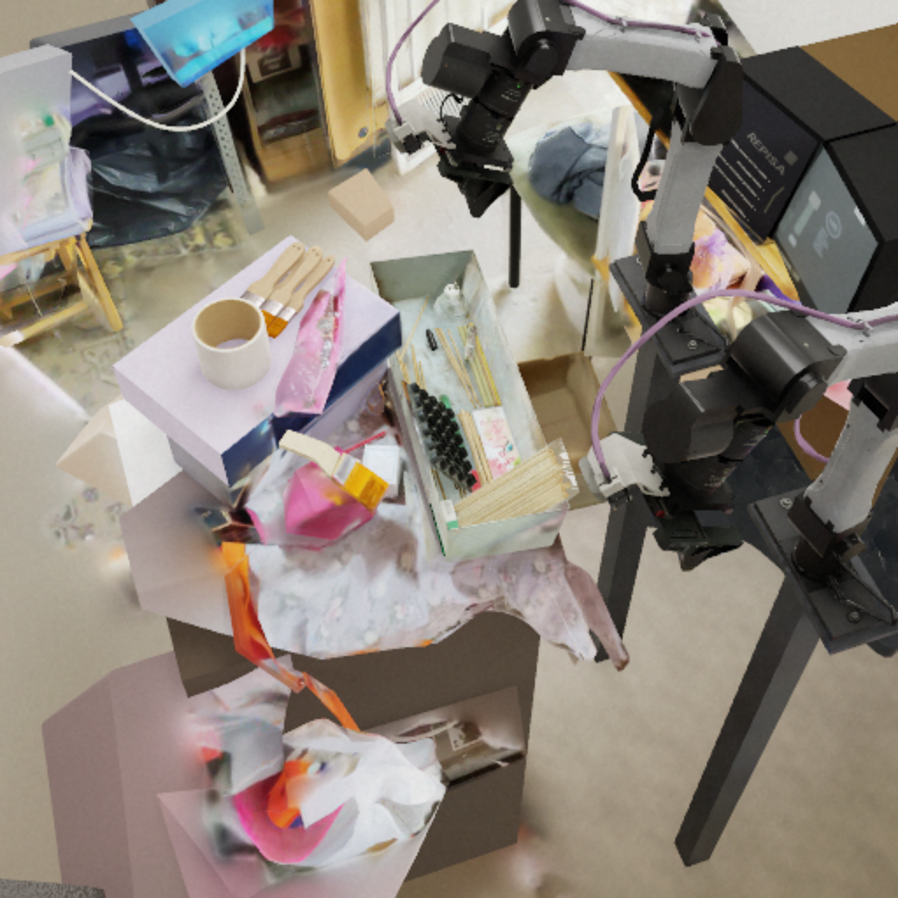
Kindly provide the distance between the small paint brush at pixel [313, 262] and the orange paint brush at pixel [295, 442]. I need it in m. Roughly is fine.
I get 0.3 meters.

Distance of the white plastic bag at pixel [355, 790] from the lens, in m? Roughly is fine.
Estimated at 1.6 meters.

Depth of the small paint brush at pixel [313, 262] from the viewer, in m? Roughly is fine.
About 1.7 meters from the camera.

Would you say the tape roll is wider than 0.1 meters? Write 1 for yes and 0 for no.
0

